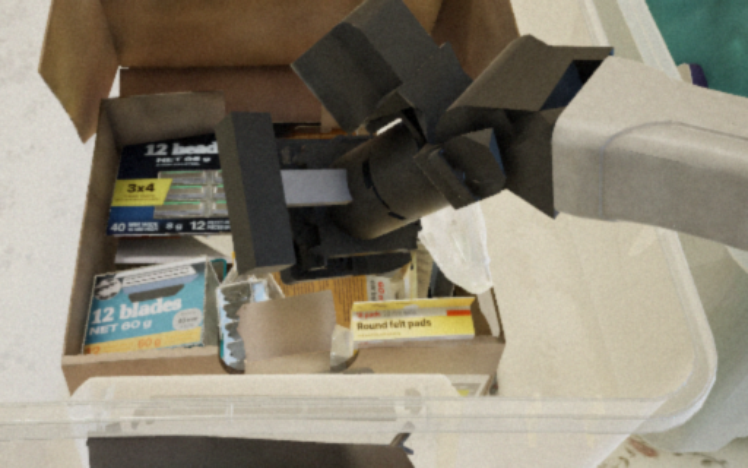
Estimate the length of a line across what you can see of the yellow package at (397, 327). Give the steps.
Real size ≈ 8.1 cm
Opposite edges: (350, 330), (473, 323)
Apparent size = √((473 - 350)² + (330 - 323)²) = 123 px
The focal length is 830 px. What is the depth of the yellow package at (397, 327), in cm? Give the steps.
Distance = focal length · real size / apparent size = 830 · 8.1 / 123 = 54.7 cm
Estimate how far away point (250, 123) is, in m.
0.474
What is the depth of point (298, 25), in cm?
70.3
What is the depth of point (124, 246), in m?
0.662
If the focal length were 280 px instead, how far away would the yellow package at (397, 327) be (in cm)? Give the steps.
Distance = focal length · real size / apparent size = 280 · 8.1 / 123 = 18.4 cm
